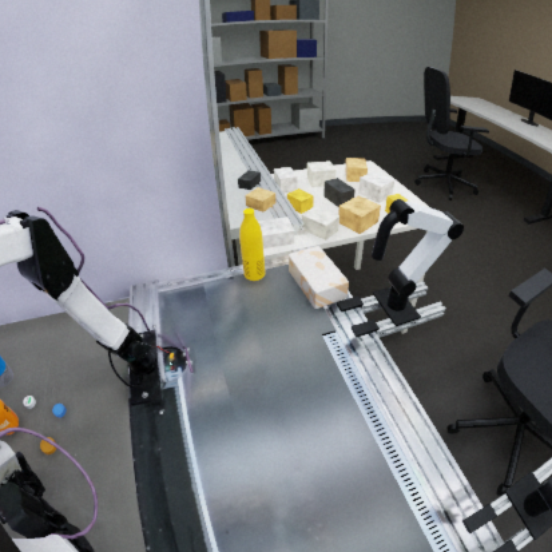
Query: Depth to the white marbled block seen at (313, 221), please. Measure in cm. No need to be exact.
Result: From the viewpoint of this photo, the white marbled block seen at (313, 221) is 122 cm away.
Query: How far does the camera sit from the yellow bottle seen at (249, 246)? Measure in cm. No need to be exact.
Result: In camera coordinates, the yellow bottle seen at (249, 246) has a depth of 93 cm.
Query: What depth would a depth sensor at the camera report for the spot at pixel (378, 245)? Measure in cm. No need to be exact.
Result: The depth of the spot at pixel (378, 245) is 74 cm.
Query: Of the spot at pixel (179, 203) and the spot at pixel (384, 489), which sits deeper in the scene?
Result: Of the spot at pixel (179, 203) and the spot at pixel (384, 489), the one sitting further away is the spot at pixel (179, 203).
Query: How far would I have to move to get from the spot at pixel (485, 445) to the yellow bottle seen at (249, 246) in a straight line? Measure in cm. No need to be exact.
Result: As the crow flies, the spot at pixel (485, 445) to the yellow bottle seen at (249, 246) is 133 cm.
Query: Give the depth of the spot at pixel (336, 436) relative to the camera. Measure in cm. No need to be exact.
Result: The estimated depth of the spot at pixel (336, 436) from the camera is 65 cm.
